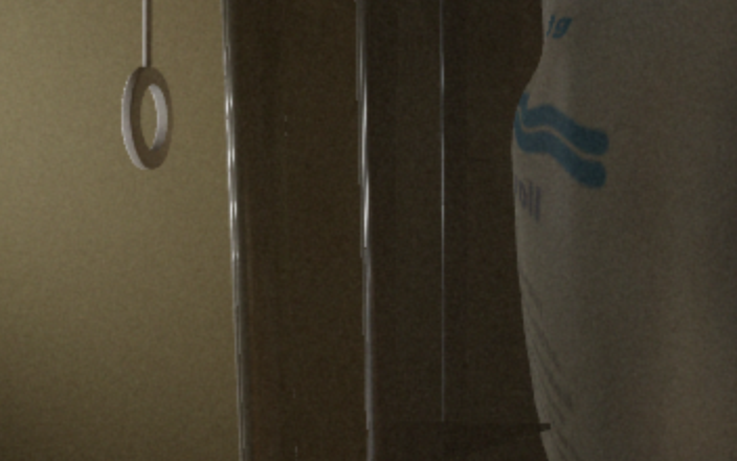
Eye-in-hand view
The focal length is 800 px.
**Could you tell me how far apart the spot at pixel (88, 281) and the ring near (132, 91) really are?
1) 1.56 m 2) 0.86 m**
2)

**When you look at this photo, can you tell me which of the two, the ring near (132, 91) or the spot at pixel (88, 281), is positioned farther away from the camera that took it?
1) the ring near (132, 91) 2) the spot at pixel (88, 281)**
2)

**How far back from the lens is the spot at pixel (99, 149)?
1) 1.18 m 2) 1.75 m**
2)

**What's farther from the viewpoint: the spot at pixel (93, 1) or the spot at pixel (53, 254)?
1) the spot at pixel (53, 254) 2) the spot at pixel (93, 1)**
1)

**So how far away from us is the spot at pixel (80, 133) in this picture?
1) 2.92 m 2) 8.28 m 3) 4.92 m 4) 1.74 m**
4)

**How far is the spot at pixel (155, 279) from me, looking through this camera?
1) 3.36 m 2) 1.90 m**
2)

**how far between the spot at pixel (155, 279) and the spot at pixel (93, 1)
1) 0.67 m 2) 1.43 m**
1)

